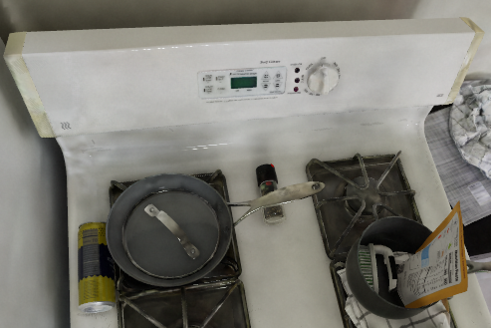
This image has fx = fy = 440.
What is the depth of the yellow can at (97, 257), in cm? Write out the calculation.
Real span ≈ 15.2 cm
Edges: (97, 221), (97, 311)
Span in the image = 311 - 221 = 90 px
Distance = focal length × real span / span in the image = 440 × 15.2 / 90 = 74.3 cm
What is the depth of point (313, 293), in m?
0.819
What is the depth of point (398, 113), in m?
0.948
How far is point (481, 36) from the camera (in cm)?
77.3
